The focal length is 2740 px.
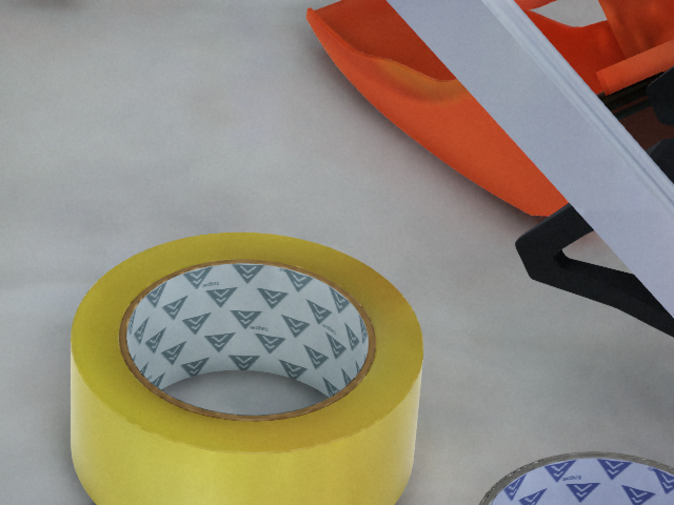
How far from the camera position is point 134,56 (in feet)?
3.51

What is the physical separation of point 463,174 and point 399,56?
73 millimetres

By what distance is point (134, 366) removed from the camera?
847 mm

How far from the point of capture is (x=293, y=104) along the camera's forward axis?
104.9cm

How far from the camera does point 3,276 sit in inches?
37.53

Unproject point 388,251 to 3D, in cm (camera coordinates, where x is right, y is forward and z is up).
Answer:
(1.8, 97.7, 0.0)

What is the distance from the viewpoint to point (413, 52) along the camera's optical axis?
1068 mm

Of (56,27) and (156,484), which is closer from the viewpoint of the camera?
(156,484)

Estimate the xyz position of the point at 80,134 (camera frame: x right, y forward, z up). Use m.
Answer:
(-0.096, 1.025, 0.044)

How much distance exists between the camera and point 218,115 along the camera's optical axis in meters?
1.04

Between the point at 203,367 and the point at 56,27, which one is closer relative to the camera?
the point at 203,367

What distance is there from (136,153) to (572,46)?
0.564ft

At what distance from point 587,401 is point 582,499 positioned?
0.09 m

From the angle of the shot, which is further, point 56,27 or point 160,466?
point 56,27

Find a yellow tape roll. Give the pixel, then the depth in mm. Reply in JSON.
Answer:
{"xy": [261, 319], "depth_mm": 906}

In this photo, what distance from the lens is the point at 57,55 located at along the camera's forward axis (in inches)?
42.01

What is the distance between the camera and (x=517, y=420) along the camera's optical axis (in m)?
0.91

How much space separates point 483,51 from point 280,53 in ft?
1.60
